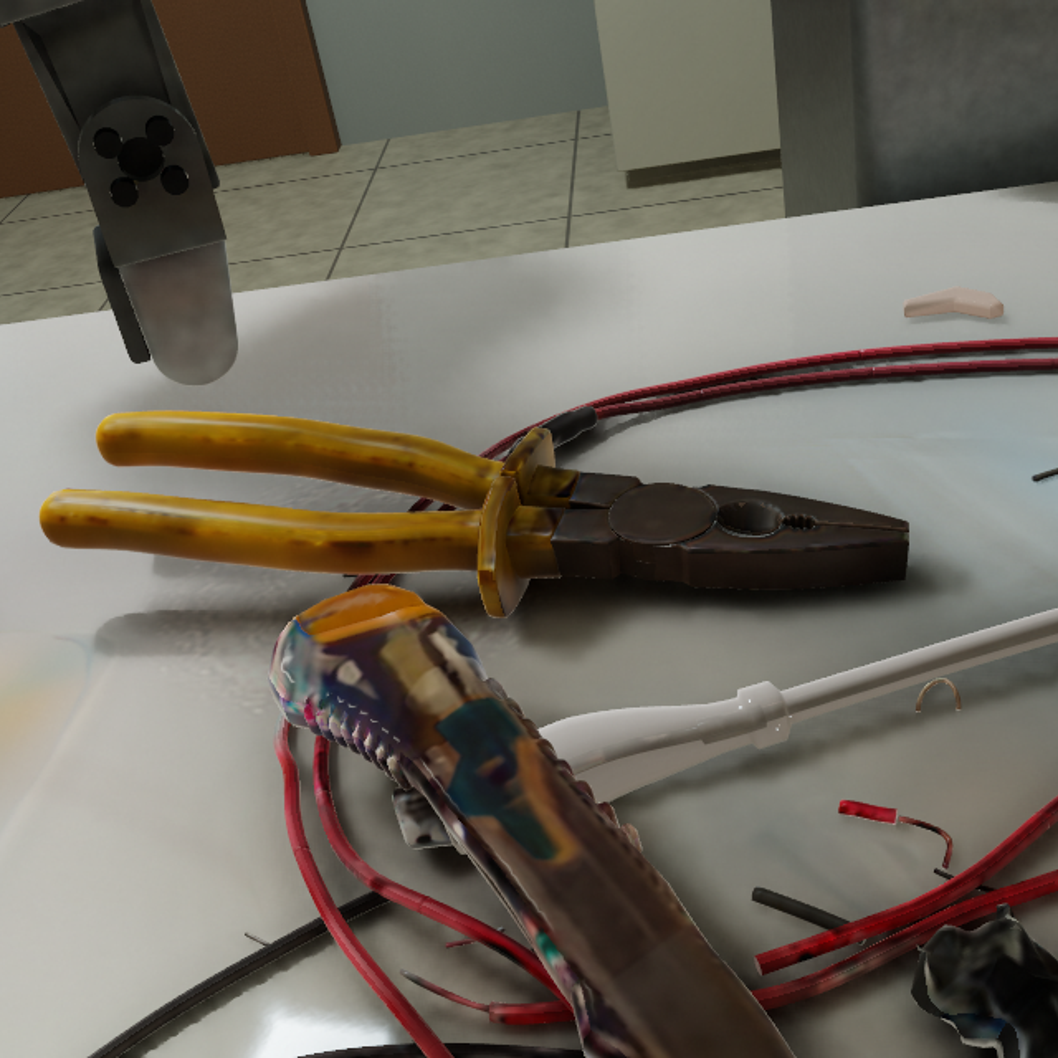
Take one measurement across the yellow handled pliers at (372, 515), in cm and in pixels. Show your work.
Physical size ≈ 21.5 cm
Edge pixels: (45, 500), (909, 541)
Size in the image = sqrt((909 - 45)^2 + (541 - 500)^2) = 865 px
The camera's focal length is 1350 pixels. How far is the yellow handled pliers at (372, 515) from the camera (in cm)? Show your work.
Depth = focal length * physical size / size in the image = 1350 * 21.5 / 865 = 33.6 cm
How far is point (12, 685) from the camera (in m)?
0.343
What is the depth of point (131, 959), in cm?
26.2
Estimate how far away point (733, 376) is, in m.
0.409
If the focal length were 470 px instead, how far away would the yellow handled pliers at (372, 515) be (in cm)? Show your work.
Depth = focal length * physical size / size in the image = 470 * 21.5 / 865 = 11.7 cm
